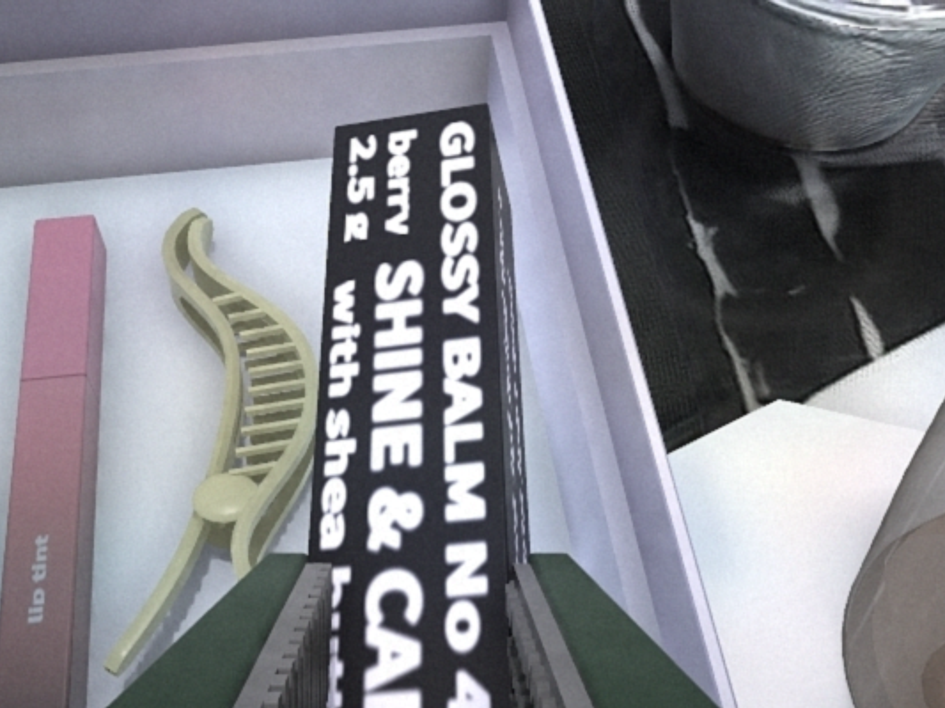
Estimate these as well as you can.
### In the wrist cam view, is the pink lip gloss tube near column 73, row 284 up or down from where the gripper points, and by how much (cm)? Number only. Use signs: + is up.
+4.7

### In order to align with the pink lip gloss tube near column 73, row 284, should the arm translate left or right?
left

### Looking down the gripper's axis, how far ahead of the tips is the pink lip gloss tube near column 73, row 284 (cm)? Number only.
11.3

